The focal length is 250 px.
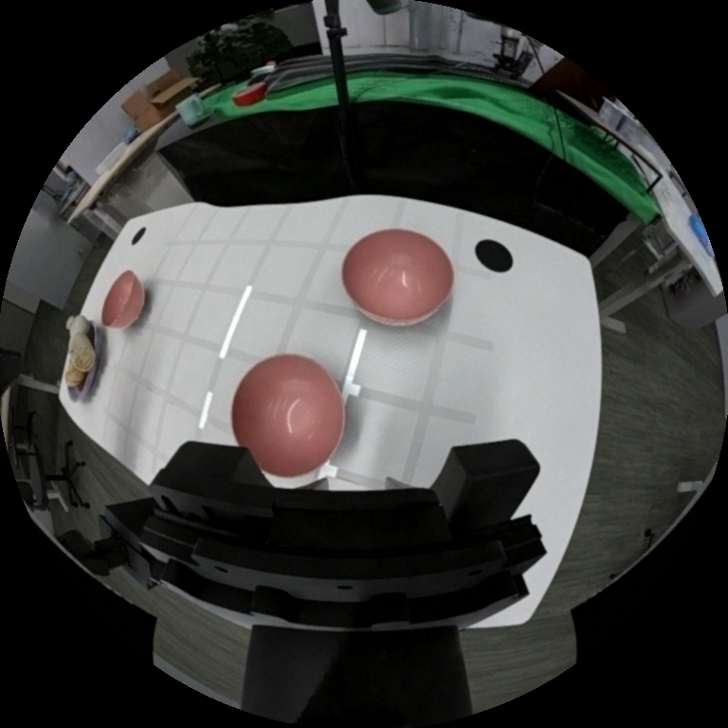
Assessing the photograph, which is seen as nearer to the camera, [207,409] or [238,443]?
[238,443]

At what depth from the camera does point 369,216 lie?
33.6 cm

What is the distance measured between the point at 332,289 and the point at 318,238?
0.096m

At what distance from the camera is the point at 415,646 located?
26 millimetres

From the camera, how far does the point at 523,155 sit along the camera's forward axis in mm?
348

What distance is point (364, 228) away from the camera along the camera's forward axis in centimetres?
33.1

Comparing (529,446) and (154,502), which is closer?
(529,446)

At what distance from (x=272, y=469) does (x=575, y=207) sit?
825mm

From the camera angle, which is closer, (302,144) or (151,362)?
(151,362)

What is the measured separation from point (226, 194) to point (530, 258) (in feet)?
3.339

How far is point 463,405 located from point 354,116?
25.37 inches

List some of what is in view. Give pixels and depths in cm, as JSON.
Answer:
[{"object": "red tape", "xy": [246, 101], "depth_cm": 35.7}, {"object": "pink bowl", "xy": [304, 431], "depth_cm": 26.8}, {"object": "toy swiss roll", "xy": [82, 353], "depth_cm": 26.8}]

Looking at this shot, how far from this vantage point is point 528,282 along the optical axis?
0.290m

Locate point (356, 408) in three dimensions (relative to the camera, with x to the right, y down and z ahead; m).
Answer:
(-0.008, 0.048, 0.273)

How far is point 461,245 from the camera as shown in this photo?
31.1 cm

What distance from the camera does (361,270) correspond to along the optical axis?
28.5cm

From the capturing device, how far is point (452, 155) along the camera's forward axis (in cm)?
43.1

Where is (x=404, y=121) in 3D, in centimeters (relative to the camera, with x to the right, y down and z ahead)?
(9.0, -54.2, 37.6)
